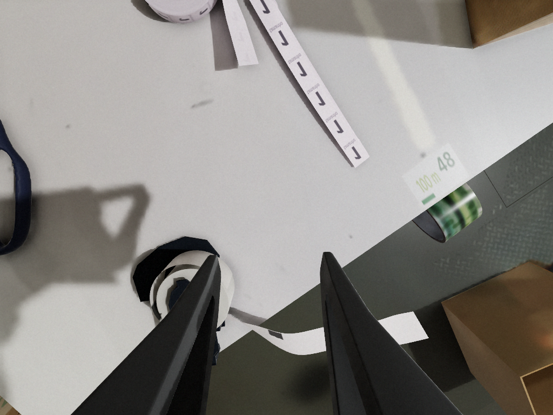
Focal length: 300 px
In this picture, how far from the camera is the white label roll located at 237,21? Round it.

0.22 m

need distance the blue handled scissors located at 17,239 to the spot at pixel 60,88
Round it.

0.13 m

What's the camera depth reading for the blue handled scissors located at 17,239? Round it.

0.25 m

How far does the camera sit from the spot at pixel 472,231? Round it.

1.22 m

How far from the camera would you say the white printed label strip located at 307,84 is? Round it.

0.23 m

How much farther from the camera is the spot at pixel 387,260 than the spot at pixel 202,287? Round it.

1.15 m

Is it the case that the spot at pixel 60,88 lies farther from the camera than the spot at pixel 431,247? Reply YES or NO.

NO

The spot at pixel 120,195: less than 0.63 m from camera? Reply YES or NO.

YES

